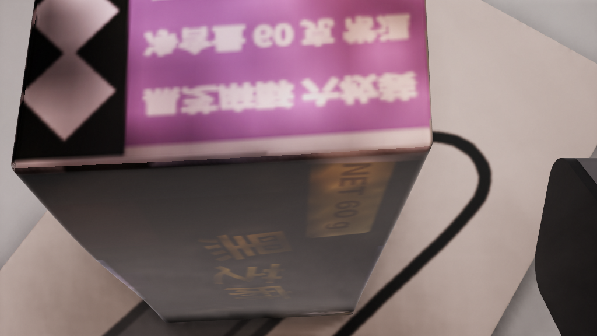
Question: What's the spacing between the jaw tips and pixel (357, 320), in inches? Number only.
Answer: 2.9

Question: Please state the horizontal and vertical adjustment that aligns the gripper's axis with pixel (65, 234). (Unit: inches) Number only. Count left and up as positive.
Answer: [+2.1, -1.7]

Question: How far does the hand need to go straight ahead to be even with pixel (65, 234), in inches? Number only.
Answer: 2.2

Question: Please say if pixel (516, 266) is on the left or right of the tool.
Answer: right

Question: Give the vertical distance between the gripper's pointing direction and pixel (516, 266) in the hand-mounted camera view. (Unit: inches) Number only. Positive means up.
Answer: -1.9

